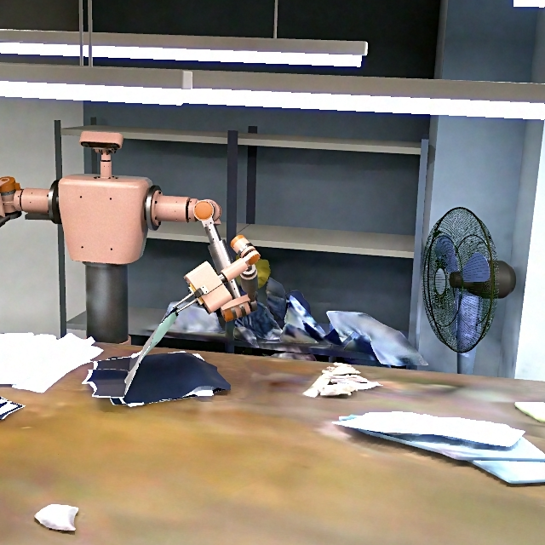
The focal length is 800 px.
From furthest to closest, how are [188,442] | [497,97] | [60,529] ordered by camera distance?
[188,442] > [60,529] > [497,97]

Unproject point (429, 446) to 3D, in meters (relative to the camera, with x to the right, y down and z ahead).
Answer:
(0.417, 0.463, 2.133)

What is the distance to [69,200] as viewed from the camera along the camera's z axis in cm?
288.6

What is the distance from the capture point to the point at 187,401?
2.439 metres

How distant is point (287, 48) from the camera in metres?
2.233

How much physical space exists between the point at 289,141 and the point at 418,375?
4.736 ft

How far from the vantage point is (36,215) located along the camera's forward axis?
2985 mm

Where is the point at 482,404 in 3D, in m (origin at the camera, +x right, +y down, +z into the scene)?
(0.655, 0.413, 2.507)

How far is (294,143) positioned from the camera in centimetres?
372.7

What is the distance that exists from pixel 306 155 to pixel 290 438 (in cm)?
234.8

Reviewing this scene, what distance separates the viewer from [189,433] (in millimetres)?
2222

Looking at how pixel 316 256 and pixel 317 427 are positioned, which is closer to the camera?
pixel 317 427

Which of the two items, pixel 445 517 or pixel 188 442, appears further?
pixel 188 442

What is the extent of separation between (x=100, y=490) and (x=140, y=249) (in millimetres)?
1252

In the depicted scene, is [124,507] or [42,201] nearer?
[124,507]

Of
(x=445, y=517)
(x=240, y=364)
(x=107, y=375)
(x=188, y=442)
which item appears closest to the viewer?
(x=445, y=517)

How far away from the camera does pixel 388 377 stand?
2709 mm

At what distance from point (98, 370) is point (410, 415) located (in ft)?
3.270

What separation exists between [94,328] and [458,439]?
146.2 cm

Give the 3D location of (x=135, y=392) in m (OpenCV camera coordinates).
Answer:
(-0.422, 0.369, 2.477)

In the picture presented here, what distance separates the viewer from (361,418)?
2224mm

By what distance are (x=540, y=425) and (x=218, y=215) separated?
4.298ft

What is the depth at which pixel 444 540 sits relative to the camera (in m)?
1.745
